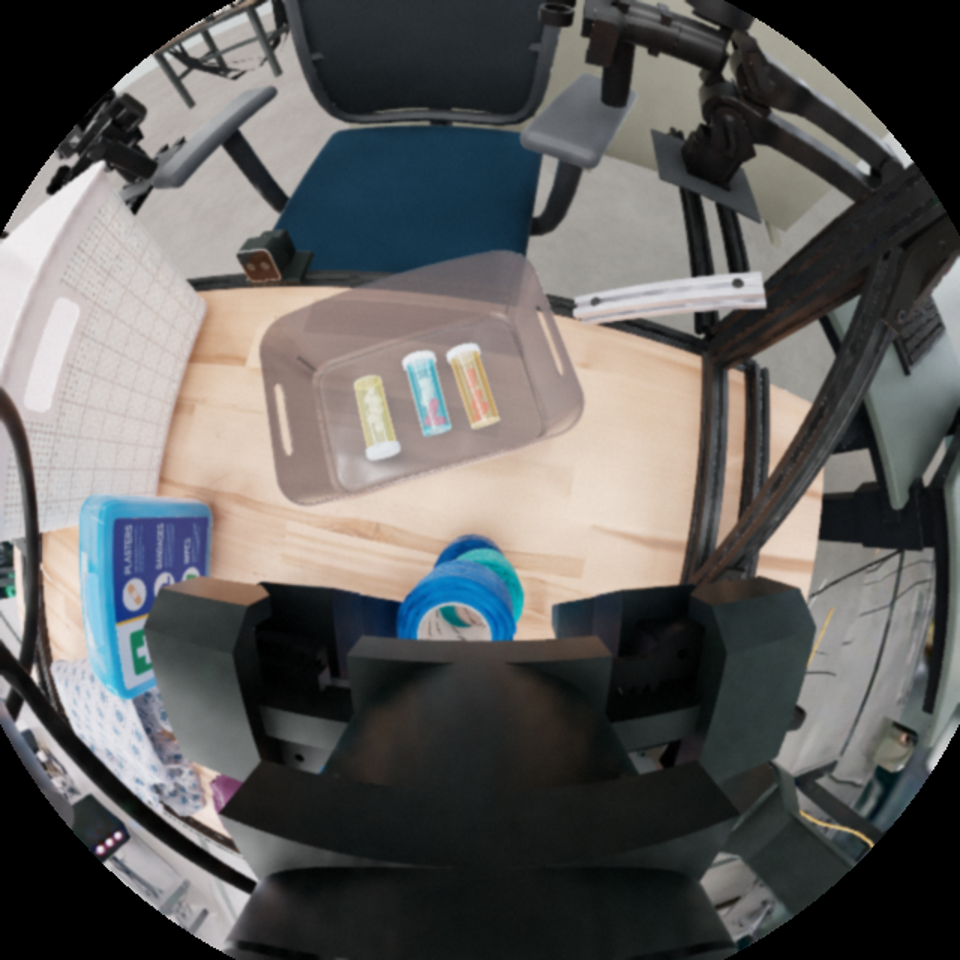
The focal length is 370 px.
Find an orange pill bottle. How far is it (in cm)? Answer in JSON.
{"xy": [482, 417], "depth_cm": 27.0}
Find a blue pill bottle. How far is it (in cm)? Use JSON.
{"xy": [422, 381], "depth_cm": 27.0}
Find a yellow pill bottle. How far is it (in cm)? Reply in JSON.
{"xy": [366, 387], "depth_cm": 27.1}
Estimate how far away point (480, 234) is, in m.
0.507
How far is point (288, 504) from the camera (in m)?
0.290
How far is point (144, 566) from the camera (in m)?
0.194
